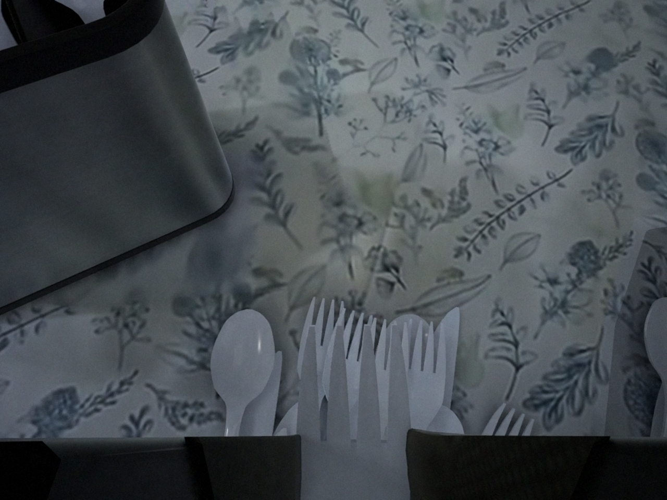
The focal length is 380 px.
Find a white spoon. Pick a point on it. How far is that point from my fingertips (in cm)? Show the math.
Where the fingertips would meet: at (353, 463), depth ≈ 7.7 cm
White spoon: at (254, 348), depth ≈ 20.3 cm
Forward = object depth - fingertip depth = 20.3 - 7.7 = 12.6 cm
Right of the fingertips ≈ -4.7 cm
Down from the fingertips ≈ 0.9 cm
Distance = √(forward² + right² + down²) = √(12.6² + (-4.7)² + 0.9²) = 13.5 cm
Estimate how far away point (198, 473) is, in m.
0.025
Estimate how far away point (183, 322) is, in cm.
20.9
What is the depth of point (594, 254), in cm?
23.6
